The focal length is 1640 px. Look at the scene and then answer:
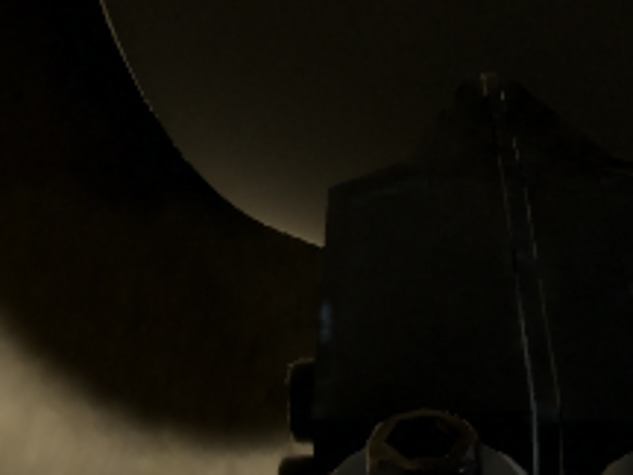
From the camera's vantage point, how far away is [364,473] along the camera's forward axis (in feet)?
0.25

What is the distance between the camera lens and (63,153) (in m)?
0.24

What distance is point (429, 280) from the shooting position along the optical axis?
0.09m

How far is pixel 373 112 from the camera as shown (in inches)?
7.97

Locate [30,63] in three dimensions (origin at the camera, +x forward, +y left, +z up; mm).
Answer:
(230, 40, 24)

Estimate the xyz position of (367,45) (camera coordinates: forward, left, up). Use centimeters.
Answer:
(19.5, -0.6, 2.3)

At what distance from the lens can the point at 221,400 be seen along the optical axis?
276 mm

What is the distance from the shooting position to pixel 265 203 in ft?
0.81

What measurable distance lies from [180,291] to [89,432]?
0.092 ft

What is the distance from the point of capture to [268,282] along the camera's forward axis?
284 millimetres

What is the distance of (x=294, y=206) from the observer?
9.43 inches

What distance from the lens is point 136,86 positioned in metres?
0.25

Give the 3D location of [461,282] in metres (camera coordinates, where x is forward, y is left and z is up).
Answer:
(0.093, -0.008, -0.003)
